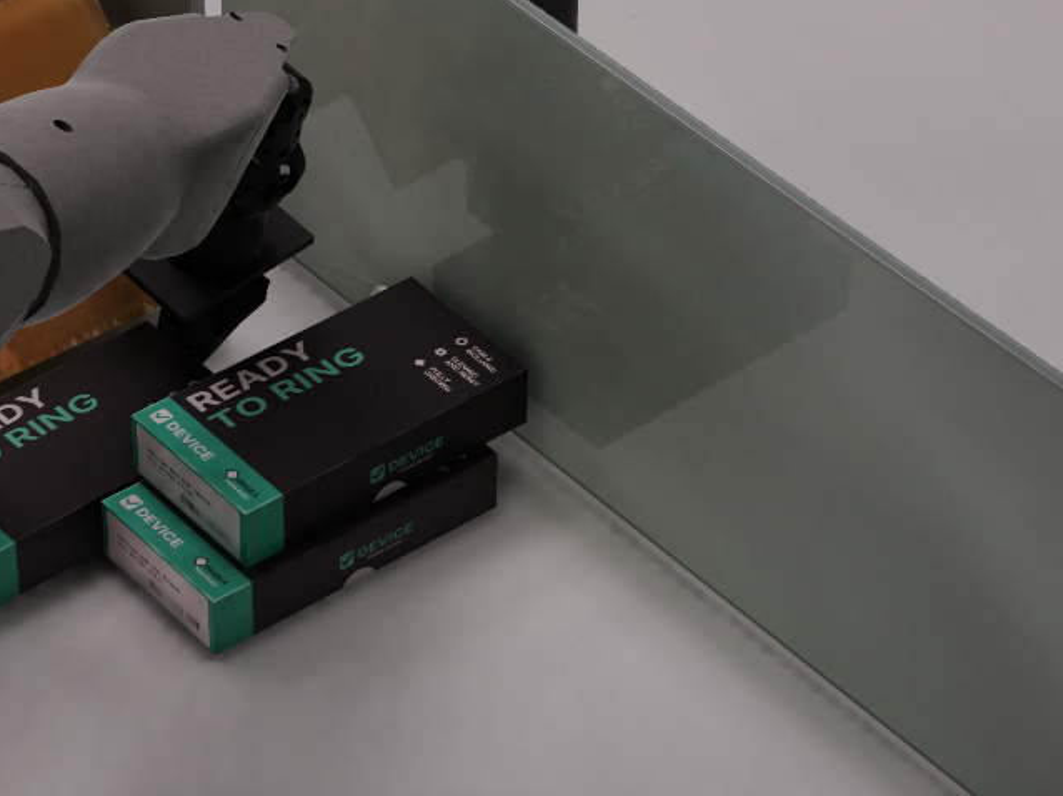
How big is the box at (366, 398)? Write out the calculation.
Actual span ≈ 20.4 cm
Edges: (171, 501), (486, 336)
Span in pixels = sqrt((486 - 171)^2 + (501 - 336)^2) = 356 px
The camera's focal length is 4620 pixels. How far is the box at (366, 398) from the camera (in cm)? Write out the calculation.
Depth = focal length * actual span / span in pixels = 4620 * 20.4 / 356 = 264.7 cm
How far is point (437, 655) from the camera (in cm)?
250.8
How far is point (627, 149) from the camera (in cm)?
241.4
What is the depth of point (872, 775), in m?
2.438
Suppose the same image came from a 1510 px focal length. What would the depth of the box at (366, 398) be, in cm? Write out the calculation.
Depth = focal length * actual span / span in pixels = 1510 * 20.4 / 356 = 86.5 cm
